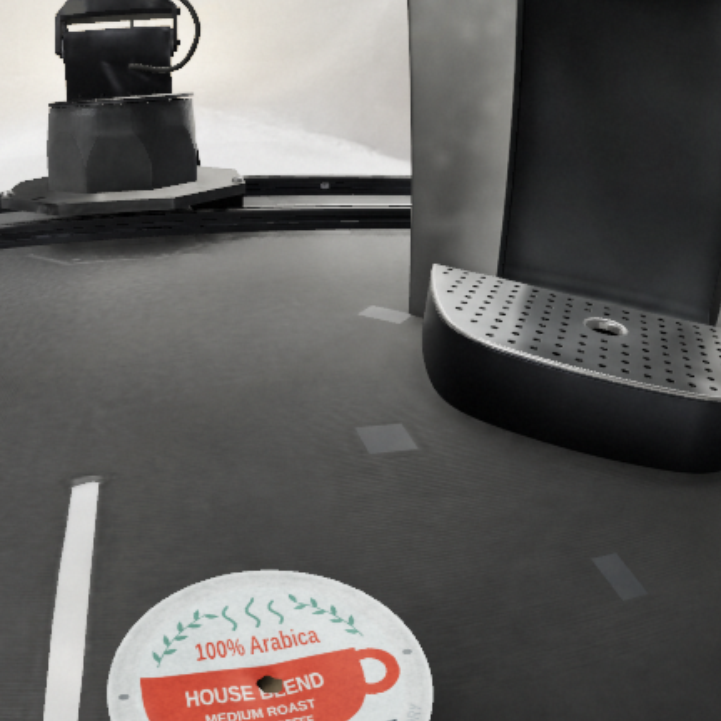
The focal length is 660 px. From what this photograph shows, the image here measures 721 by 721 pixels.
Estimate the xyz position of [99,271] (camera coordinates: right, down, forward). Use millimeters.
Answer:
(-178, -63, 421)

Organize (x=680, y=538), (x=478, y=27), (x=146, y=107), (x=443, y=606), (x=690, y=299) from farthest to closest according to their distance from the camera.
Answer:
1. (x=146, y=107)
2. (x=690, y=299)
3. (x=478, y=27)
4. (x=680, y=538)
5. (x=443, y=606)

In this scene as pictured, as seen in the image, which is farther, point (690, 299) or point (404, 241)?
point (404, 241)

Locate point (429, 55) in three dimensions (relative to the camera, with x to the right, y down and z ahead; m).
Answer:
(0.038, -0.149, 0.299)

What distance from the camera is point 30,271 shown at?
0.420 metres

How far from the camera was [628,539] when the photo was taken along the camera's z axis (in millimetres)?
198

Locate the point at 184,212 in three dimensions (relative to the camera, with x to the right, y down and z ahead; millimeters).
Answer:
(-140, -121, 508)

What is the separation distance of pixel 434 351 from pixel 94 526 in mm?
160

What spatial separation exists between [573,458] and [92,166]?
40.1 centimetres

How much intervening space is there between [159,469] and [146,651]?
128 millimetres

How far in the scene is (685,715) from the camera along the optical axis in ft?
0.439

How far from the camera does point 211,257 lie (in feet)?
1.501

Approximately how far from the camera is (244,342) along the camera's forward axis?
0.320 metres

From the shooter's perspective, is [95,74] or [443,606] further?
[95,74]

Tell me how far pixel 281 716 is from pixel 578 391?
0.592ft

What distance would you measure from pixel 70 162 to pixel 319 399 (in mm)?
329

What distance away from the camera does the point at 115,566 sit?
0.169 meters

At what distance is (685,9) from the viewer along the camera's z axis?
261 millimetres

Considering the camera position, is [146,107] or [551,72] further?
[146,107]

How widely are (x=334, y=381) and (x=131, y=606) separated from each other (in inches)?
5.92

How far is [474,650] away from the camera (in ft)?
0.505

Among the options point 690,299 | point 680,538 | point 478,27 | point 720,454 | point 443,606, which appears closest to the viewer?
point 443,606

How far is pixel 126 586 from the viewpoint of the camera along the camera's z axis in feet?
0.533
